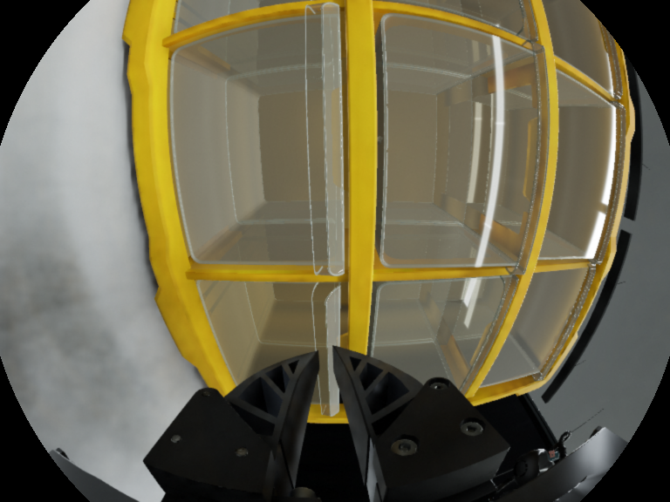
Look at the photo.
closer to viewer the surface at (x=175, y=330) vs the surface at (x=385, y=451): The surface at (x=385, y=451).
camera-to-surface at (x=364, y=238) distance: 9.7 cm.
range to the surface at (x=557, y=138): 7.3 cm.
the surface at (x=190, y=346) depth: 11.9 cm.
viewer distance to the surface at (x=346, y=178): 9.3 cm.
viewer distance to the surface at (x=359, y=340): 12.0 cm.
